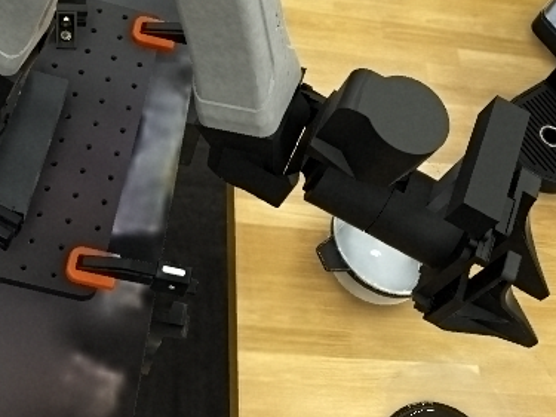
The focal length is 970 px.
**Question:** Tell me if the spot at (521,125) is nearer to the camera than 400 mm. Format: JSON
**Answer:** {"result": false}

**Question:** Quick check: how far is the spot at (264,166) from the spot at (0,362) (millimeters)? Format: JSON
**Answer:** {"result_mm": 284}

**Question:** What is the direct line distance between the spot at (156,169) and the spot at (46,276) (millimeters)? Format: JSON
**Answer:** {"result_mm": 149}

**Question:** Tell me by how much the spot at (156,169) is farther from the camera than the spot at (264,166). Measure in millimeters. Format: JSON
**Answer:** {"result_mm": 229}

